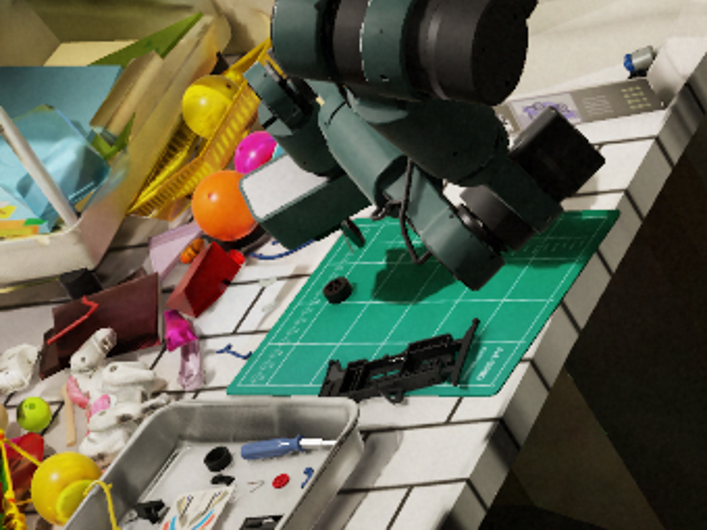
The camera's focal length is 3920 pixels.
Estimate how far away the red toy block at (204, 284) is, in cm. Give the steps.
Actual span ≈ 3.6 cm
Endpoints: (186, 272), (220, 295)
Apparent span = √((220 - 186)² + (295 - 272)²) = 41 px
Depth = focal length × actual span / apparent span = 3920 × 3.6 / 41 = 344.2 cm
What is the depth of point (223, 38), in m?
3.766
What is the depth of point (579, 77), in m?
3.445
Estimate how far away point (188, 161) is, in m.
3.670
